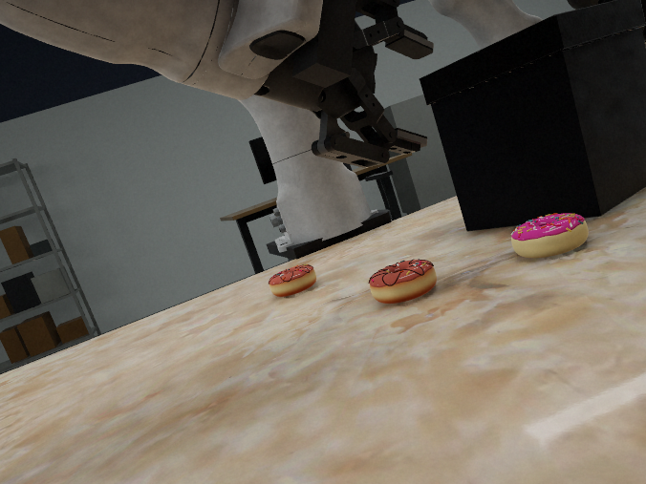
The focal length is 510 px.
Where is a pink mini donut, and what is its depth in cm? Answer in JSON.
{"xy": [568, 230], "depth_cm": 38.5}
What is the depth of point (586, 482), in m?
0.167
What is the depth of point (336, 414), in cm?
26.9
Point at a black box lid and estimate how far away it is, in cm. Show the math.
Location: (562, 27)
Endpoints: (524, 28), (537, 61)
Size in the image = sqrt((537 - 524)**2 + (61 - 28)**2) = 35 px
Real size ~ 2.9 cm
Depth = focal length * real size / size in the image = 510 * 2.9 / 35 = 42.3 cm
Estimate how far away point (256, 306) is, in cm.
57.9
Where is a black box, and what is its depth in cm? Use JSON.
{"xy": [509, 153], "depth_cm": 49.8}
